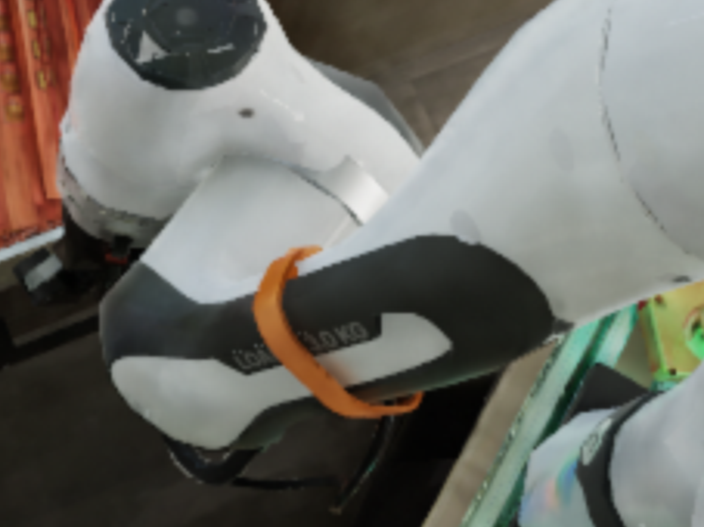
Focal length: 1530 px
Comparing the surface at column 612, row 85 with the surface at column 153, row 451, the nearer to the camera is the surface at column 612, row 85.
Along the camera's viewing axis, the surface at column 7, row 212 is 1101 mm out.
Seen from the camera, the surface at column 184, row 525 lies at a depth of 1784 mm.
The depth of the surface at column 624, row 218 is 491 mm.
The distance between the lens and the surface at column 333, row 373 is 592 mm.
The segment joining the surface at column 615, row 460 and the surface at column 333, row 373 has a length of 372 mm.
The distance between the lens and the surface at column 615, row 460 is 920 mm.
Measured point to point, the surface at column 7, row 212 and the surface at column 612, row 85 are 709 mm apart.
